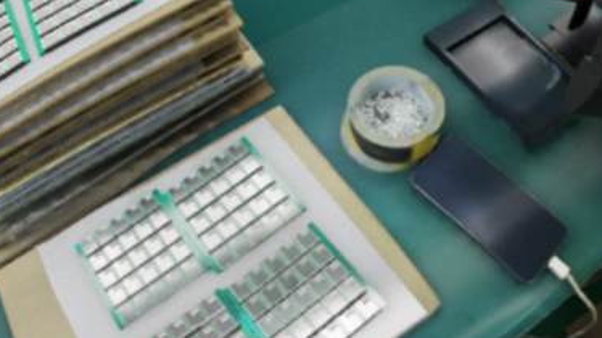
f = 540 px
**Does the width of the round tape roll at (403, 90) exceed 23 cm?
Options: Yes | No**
No

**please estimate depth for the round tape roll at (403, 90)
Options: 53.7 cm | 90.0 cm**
53.7 cm

